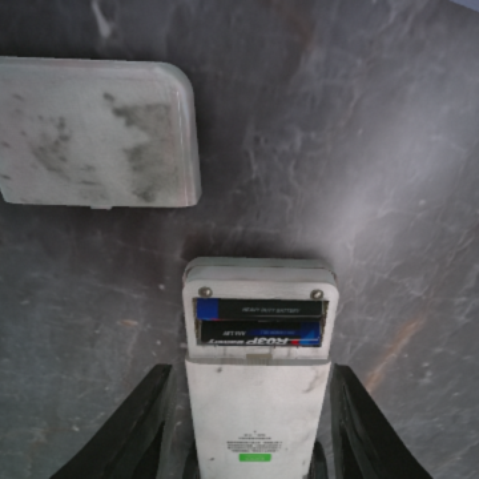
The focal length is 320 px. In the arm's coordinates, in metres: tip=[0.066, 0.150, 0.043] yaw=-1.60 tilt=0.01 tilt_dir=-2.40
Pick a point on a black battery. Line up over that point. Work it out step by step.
Black battery: at (272, 313)
Spot straight below the gripper: (256, 343)
Offset right in the picture ≈ 0.005 m
Offset up in the picture ≈ 0.014 m
Picture right, in the arm's axes = (cos(yaw), sin(yaw)) = (cos(-1.60), sin(-1.60)) = (-0.029, -1.000)
Picture up, in the arm's axes = (-sin(yaw), cos(yaw)) = (1.000, -0.029)
Move = offset right * picture right + offset up * picture up = 0.005 * (-0.029, -1.000) + 0.014 * (1.000, -0.029) = (0.014, -0.005) m
Target = tip + move = (0.066, 0.150) + (0.014, -0.005) = (0.080, 0.145) m
Length of the move = sqrt(0.014^2 + (-0.005)^2) = 0.015 m
Lined up already (within 0.02 m)? 0.015 < 0.02, so yes
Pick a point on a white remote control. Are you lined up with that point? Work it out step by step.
White remote control: at (257, 429)
Spot straight below the gripper: (256, 343)
Offset right in the picture ≈ 0.000 m
Offset up in the picture ≈ -0.050 m
Picture right, in the arm's axes = (cos(yaw), sin(yaw)) = (cos(-1.60), sin(-1.60)) = (-0.029, -1.000)
Picture up, in the arm's axes = (-sin(yaw), cos(yaw)) = (1.000, -0.029)
Move = offset right * picture right + offset up * picture up = 0.000 * (-0.029, -1.000) + (-0.050) * (1.000, -0.029) = (-0.050, 0.001) m
Target = tip + move = (0.066, 0.150) + (-0.050, 0.001) = (0.016, 0.151) m
Length of the move = sqrt((-0.050)^2 + 0.001^2) = 0.050 m
Lined up (within 0.02 m)? 0.050 >= 0.02, so no
